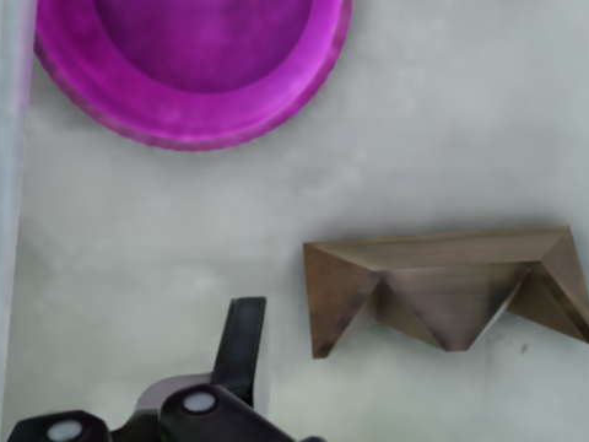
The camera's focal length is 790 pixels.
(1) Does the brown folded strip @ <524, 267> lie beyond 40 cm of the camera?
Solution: nope
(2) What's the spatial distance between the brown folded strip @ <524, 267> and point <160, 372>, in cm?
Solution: 9.3
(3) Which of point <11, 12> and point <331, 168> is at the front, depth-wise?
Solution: point <11, 12>
